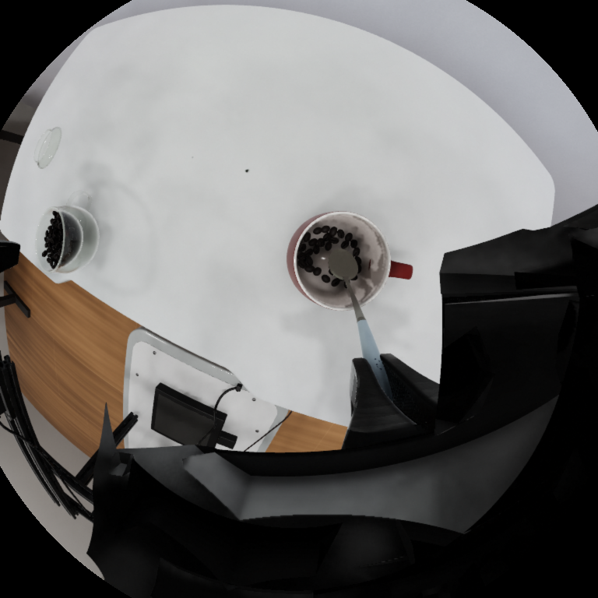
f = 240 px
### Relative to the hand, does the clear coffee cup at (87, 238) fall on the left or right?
For the clear coffee cup at (87, 238), it's left.

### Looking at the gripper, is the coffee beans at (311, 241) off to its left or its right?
Left, that's it.

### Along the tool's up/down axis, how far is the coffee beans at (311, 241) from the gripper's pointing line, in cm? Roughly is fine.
Looks like 6 cm up.

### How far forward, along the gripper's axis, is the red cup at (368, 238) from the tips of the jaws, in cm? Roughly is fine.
12 cm forward.

